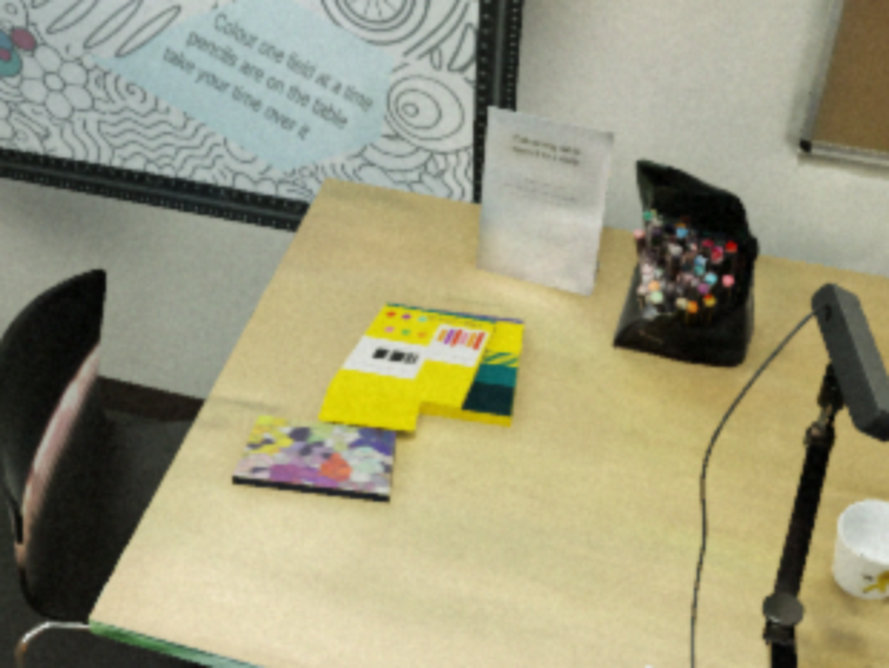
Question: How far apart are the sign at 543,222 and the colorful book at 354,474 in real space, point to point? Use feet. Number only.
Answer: 1.6

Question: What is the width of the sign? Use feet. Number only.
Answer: 0.6

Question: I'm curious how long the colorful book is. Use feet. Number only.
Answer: 0.7

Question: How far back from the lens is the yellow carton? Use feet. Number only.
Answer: 6.9

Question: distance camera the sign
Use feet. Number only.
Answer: 7.1

